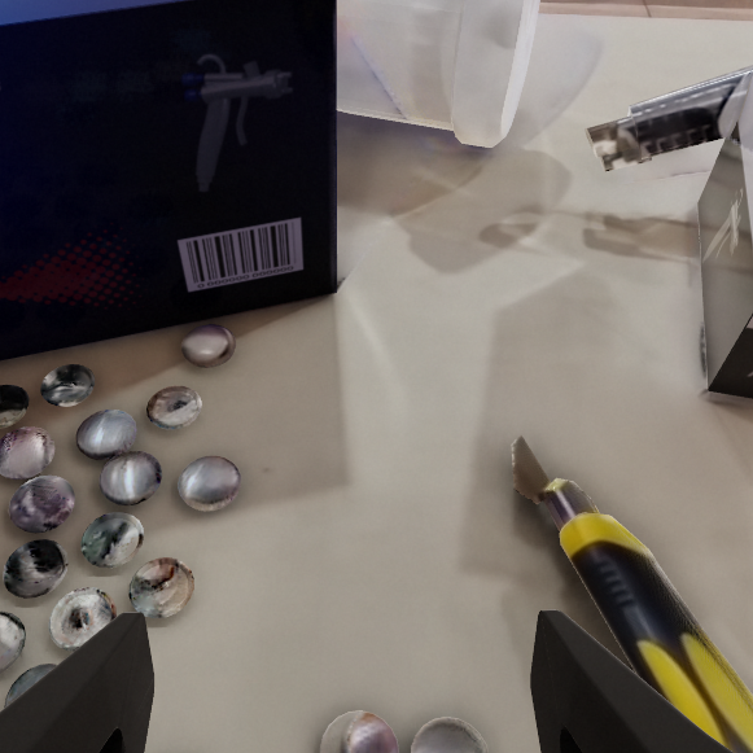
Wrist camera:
Comparing distances from the fingertips to the surface at (x=90, y=614) and to the surface at (x=53, y=340), the shorter one belongs to the surface at (x=90, y=614).
The z-distance from the camera to the surface at (x=363, y=23) is 343 mm.
Along its own axes, the gripper should go toward the surface at (x=363, y=23) by 7 mm right and 74 mm up.
